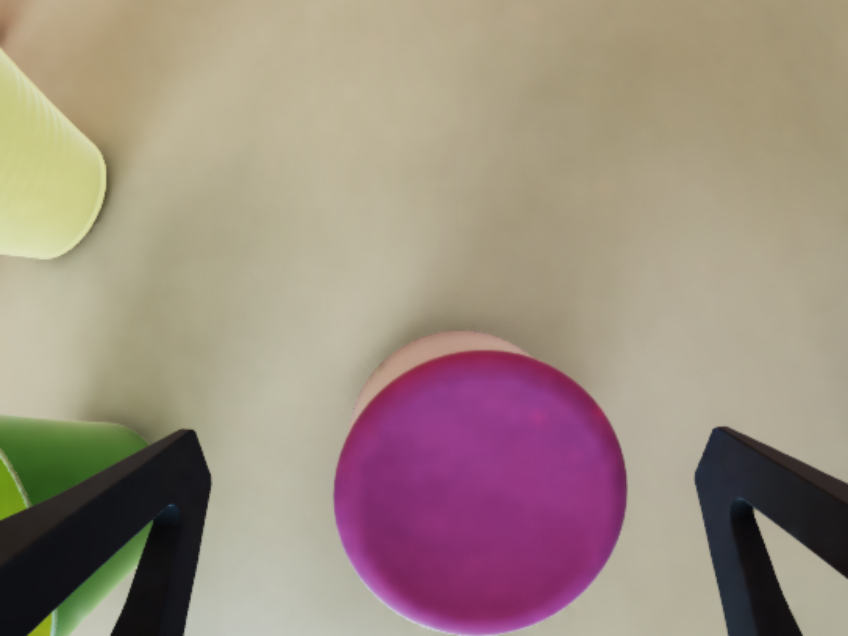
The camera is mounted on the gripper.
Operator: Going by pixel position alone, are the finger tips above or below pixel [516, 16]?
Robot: below
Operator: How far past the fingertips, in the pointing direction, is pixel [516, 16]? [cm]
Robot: 15.7 cm
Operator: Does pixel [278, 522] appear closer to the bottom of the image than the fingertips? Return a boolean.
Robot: true
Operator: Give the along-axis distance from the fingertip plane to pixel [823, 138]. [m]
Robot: 0.136 m
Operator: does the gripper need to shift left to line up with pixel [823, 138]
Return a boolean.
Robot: false
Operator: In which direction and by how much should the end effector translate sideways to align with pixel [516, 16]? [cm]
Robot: right: 3.0 cm
